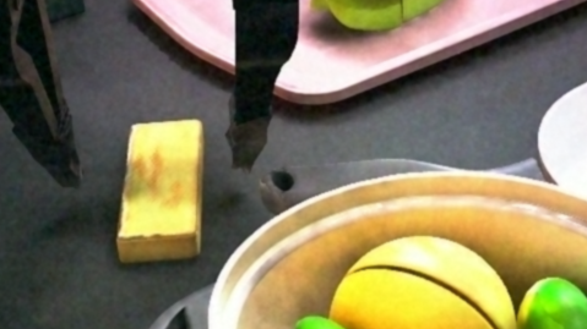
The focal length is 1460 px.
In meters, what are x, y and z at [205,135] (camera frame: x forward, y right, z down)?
(0.545, -0.033, -0.011)

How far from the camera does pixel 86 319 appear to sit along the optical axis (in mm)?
453

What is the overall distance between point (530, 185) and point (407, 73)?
17.1 centimetres

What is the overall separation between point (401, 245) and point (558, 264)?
46 millimetres

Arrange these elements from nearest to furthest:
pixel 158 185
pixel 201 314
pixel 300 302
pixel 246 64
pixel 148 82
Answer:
pixel 201 314 → pixel 300 302 → pixel 246 64 → pixel 158 185 → pixel 148 82

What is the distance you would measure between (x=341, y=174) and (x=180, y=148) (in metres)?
0.101

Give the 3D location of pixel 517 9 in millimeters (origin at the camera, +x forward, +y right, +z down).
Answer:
(588, 90, -63)

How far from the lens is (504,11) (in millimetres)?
609

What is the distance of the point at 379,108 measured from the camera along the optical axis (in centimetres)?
55.3

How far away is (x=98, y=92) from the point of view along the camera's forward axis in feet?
1.906

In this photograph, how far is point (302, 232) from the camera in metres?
0.394

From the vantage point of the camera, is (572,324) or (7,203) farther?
(7,203)

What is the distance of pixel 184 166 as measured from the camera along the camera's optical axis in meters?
0.506

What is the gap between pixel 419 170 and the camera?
0.437 m

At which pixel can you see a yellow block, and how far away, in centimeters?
(158, 170), 50.5 centimeters

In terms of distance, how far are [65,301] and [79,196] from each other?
62mm

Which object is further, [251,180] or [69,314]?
[251,180]

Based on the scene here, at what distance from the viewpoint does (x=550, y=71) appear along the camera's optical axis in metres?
0.567

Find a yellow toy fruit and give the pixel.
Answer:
(395, 300)
